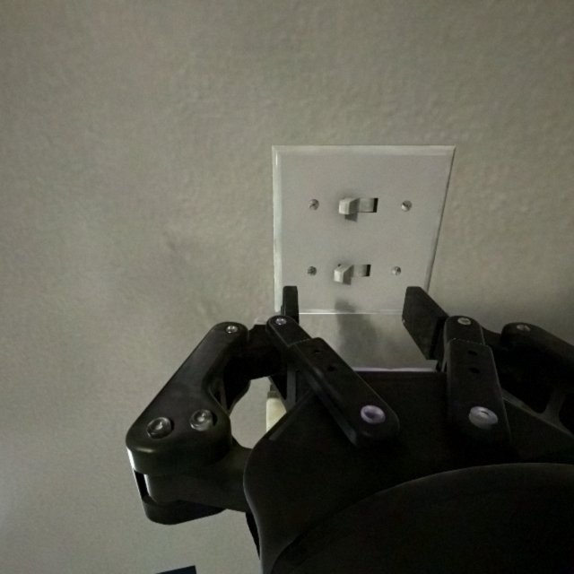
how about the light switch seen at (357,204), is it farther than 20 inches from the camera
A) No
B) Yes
A
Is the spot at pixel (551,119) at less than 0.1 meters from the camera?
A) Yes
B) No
B
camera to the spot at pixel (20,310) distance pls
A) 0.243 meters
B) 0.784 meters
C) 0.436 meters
A
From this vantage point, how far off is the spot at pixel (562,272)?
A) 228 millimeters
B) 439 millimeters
A
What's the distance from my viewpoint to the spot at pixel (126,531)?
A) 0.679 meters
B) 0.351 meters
B
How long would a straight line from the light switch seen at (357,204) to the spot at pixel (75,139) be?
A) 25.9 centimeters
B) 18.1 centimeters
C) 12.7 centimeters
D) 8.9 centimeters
B
